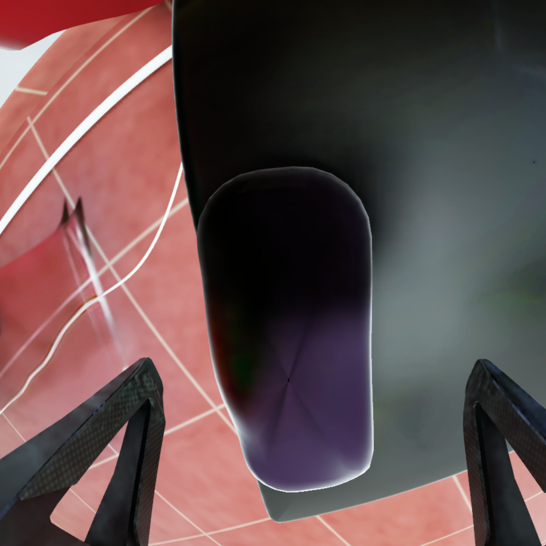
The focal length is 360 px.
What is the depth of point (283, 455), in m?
0.199
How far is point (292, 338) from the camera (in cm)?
16.5
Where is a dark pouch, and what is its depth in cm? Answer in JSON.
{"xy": [269, 275], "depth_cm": 15.1}
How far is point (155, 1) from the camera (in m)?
0.102
